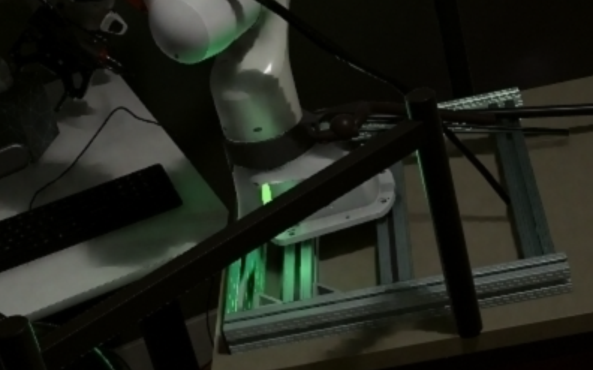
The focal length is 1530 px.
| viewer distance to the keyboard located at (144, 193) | 2.4 meters |
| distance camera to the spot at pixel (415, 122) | 1.7 meters |
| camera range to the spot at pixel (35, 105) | 2.6 meters |
